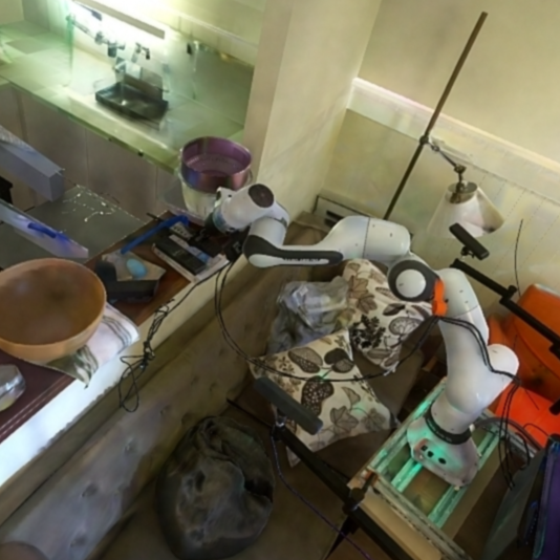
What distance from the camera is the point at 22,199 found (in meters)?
2.876

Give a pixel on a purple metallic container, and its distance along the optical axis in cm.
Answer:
(216, 166), 167.8 cm

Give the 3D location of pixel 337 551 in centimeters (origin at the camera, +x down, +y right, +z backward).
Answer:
(112.0, 23.6, -204.3)

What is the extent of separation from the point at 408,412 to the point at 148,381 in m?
1.229

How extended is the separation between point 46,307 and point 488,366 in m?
1.118

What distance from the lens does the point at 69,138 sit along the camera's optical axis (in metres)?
2.455

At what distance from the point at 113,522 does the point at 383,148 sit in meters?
1.851

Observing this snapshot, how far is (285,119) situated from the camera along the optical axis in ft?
5.621

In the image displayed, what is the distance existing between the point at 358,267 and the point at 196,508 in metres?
1.211

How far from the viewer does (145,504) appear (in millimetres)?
1556

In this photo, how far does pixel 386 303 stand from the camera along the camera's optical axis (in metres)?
2.133

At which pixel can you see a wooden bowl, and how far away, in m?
[63, 297], 1.245 m

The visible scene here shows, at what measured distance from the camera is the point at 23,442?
1.267 metres

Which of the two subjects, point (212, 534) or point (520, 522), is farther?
point (212, 534)

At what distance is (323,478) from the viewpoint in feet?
3.512

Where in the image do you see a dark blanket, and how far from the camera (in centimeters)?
(217, 512), 146.1 centimeters

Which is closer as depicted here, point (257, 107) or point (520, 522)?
point (520, 522)

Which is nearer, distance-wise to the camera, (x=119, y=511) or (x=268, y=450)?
(x=119, y=511)

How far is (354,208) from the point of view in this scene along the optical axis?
2.529m

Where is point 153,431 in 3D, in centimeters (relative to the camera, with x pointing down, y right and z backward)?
(48.0, -40.1, -154.7)
